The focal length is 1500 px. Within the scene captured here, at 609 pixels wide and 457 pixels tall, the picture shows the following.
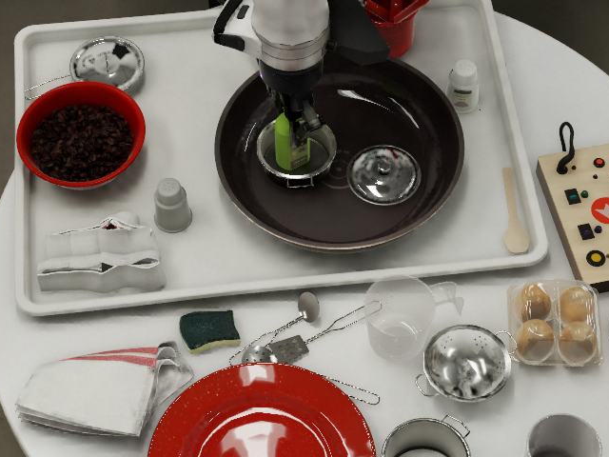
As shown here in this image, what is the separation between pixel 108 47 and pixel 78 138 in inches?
6.14

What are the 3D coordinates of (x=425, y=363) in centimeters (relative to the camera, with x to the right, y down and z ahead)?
(14.0, 15.5, 172.4)

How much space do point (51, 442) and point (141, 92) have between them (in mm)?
510

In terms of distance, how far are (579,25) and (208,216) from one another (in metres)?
1.370

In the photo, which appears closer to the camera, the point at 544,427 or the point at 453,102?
the point at 544,427

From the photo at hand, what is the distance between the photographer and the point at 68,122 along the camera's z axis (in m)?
1.937

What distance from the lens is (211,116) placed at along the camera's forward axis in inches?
77.40

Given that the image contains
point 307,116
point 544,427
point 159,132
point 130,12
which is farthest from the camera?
point 130,12

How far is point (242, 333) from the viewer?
1.793 m

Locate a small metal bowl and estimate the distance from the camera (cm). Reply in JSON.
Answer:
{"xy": [460, 349], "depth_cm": 176.2}

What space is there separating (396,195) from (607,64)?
1.209m

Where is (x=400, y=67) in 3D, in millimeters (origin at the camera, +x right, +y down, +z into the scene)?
(124, -209, 1941)

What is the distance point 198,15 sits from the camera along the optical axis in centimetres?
202.9

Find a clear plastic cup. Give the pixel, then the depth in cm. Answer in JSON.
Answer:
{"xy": [397, 320], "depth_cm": 179.7}

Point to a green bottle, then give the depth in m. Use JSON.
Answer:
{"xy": [286, 154], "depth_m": 1.877}

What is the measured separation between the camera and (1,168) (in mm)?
2830

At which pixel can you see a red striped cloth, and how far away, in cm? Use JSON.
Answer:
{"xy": [113, 387], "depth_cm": 170.8}

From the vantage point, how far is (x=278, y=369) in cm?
174.2

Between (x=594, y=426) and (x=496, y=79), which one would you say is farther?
(x=496, y=79)

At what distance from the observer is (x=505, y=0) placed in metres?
3.046

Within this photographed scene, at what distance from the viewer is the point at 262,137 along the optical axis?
6.223 feet
